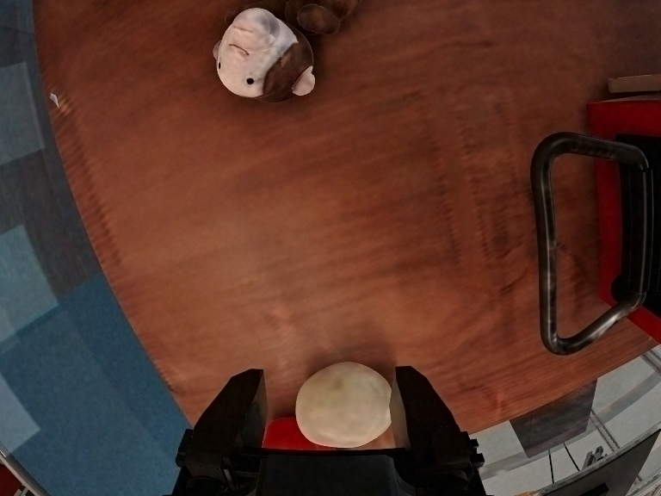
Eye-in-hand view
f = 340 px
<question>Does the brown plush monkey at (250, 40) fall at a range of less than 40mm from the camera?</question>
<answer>No.</answer>
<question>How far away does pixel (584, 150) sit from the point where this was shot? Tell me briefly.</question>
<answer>100mm, roughly.</answer>
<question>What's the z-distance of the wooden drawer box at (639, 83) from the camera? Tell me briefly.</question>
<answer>Depth: 97mm.</answer>
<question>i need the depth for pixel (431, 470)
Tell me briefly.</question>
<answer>Roughly 75mm.</answer>
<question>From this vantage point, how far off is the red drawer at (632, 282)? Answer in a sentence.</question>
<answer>It's about 116mm away.</answer>
